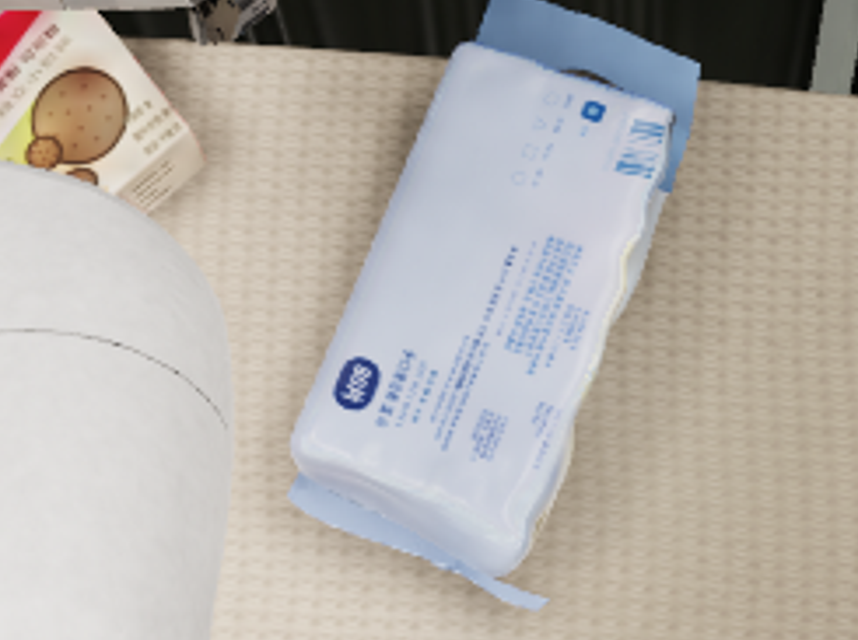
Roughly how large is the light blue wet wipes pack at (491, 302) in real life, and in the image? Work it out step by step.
Actual span ≈ 25.2 cm
Edge pixels: (408, 551), (588, 14)
Span in pixels = √((588 − 408)² + (551 − 14)²) = 566 px
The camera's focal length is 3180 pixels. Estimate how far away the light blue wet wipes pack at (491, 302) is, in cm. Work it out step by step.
Depth = focal length × actual span ÷ span in pixels = 3180 × 25.2 ÷ 566 = 141.6 cm
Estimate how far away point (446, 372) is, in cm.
132.4
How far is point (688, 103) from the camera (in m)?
1.39
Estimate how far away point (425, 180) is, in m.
1.35
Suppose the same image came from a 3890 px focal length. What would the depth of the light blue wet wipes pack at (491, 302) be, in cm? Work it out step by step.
Depth = focal length × actual span ÷ span in pixels = 3890 × 25.2 ÷ 566 = 173.2 cm
